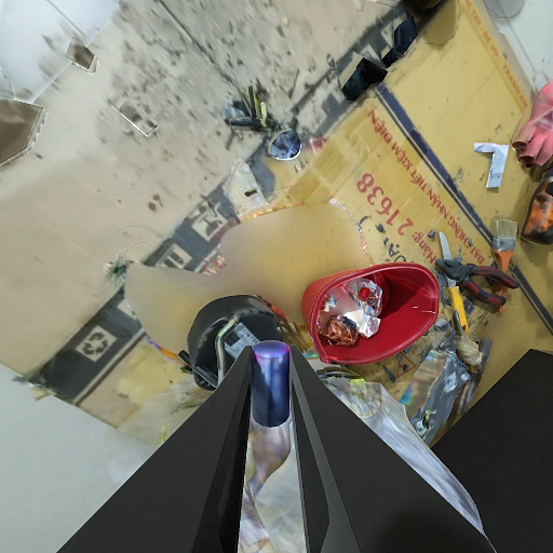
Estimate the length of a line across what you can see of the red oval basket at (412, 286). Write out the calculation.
Physical size ≈ 12.8 cm
Opposite edges: (364, 268), (380, 360)
Apparent size = √((380 - 364)² + (360 - 268)²) = 93 px
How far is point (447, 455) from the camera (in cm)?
38.9
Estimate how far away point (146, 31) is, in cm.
28.8
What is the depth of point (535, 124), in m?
0.42
